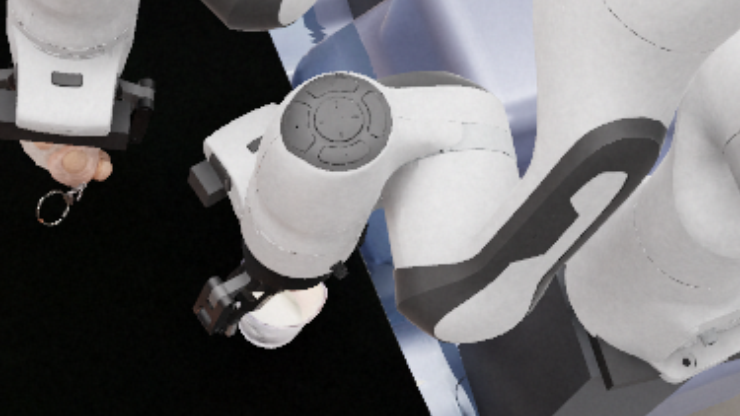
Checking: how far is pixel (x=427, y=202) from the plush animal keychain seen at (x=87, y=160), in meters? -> 0.29 m
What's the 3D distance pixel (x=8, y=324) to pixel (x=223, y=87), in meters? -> 0.29 m
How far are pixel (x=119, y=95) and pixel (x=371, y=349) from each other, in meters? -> 0.34 m
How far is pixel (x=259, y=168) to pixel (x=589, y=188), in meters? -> 0.24 m
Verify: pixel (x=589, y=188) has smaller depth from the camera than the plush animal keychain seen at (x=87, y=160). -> yes
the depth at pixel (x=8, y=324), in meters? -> 1.41 m
